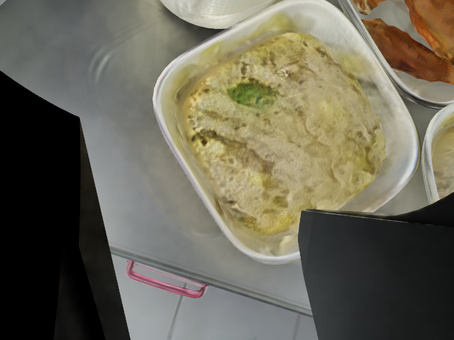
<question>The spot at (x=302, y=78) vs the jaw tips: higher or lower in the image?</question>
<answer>Higher</answer>
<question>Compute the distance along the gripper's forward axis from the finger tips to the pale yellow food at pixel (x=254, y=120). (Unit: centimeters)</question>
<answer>14.9 centimeters</answer>
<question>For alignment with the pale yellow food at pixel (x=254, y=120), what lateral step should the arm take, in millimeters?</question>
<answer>Right: 27 millimeters</answer>
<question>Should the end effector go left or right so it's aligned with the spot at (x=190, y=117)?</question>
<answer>Left</answer>
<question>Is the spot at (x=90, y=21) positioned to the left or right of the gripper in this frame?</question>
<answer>Left</answer>
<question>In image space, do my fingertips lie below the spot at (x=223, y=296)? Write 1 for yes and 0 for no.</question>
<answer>0</answer>
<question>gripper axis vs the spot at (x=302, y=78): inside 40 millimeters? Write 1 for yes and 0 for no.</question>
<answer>0</answer>
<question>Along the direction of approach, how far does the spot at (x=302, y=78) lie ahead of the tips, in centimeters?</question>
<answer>17.2 centimeters</answer>
